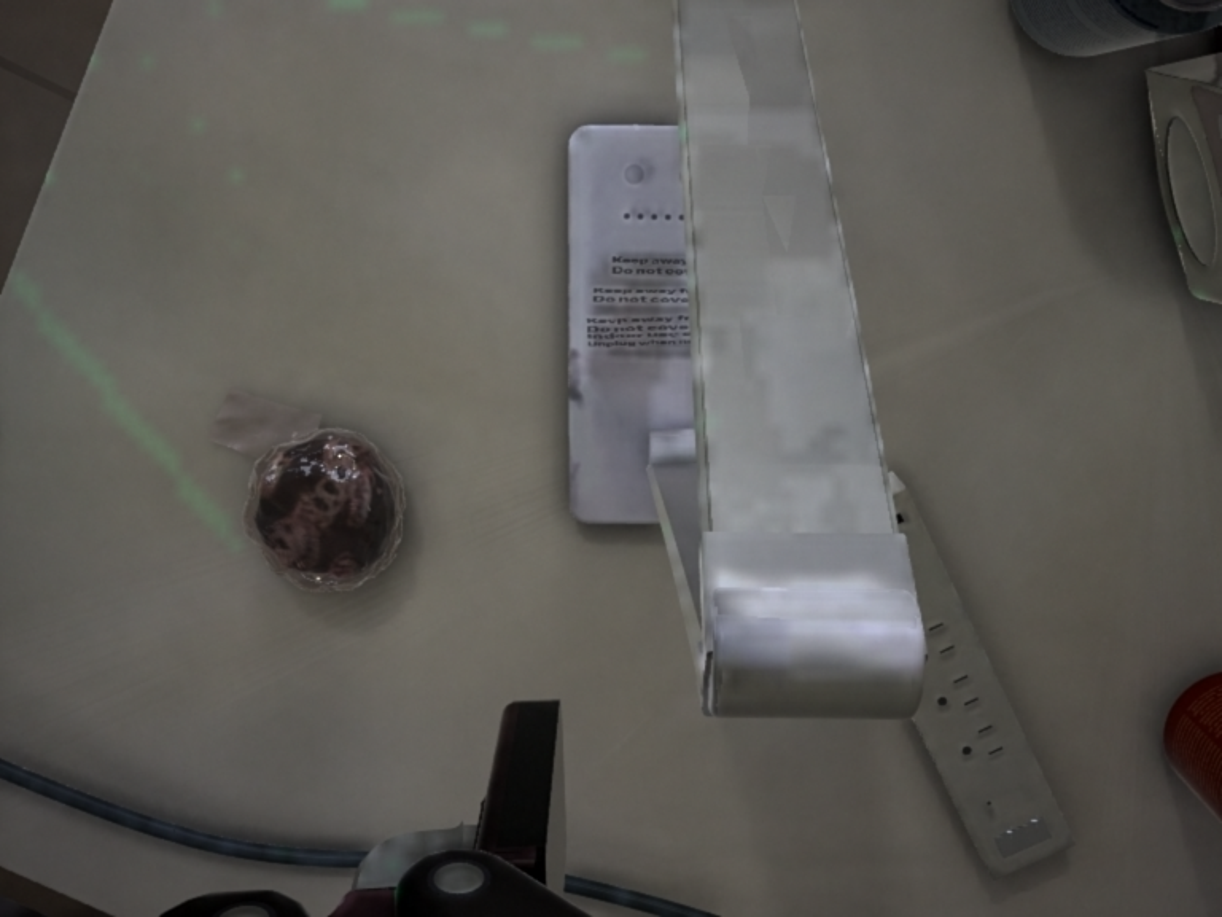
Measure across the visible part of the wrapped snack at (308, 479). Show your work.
Actual size ≈ 7.0 cm
Edge pixels: (267, 566), (333, 428)
Size in the image = sqrt((333 - 267)^2 + (566 - 428)^2) = 153 px
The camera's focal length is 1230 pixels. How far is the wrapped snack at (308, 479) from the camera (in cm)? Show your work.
Depth = focal length * actual size / size in the image = 1230 * 7.0 / 153 = 56.3 cm
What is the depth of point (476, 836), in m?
0.13
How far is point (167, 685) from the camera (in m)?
0.61
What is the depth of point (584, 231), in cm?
54.2
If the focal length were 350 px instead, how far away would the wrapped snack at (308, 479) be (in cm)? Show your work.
Depth = focal length * actual size / size in the image = 350 * 7.0 / 153 = 16.0 cm
